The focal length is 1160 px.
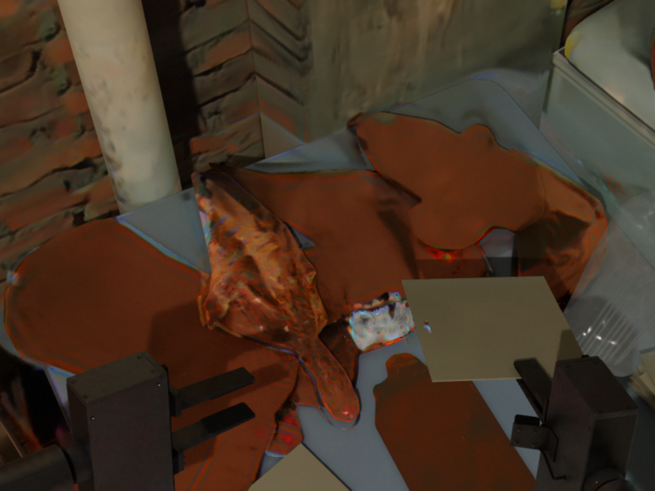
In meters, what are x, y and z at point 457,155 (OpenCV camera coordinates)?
(0.186, -0.129, 1.663)

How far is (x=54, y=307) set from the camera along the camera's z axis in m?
1.55

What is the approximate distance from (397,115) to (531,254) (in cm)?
29.9

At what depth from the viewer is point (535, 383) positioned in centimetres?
116.5

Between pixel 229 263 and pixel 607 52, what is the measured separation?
593 millimetres

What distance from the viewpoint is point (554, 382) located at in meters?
1.08

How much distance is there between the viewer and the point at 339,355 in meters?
1.50

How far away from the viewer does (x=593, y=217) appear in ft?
5.25

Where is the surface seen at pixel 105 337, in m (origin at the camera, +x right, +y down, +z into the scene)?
(-0.292, 0.121, 1.522)

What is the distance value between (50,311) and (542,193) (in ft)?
2.29

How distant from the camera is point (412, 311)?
1286mm

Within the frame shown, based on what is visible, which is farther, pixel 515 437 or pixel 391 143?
pixel 391 143

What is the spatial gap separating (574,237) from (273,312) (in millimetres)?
425

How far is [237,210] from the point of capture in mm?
1603

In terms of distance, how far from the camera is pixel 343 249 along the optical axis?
158.5 cm

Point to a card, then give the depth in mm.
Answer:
(474,346), 1232 mm

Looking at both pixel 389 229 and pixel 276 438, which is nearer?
pixel 276 438

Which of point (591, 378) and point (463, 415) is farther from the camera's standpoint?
point (463, 415)
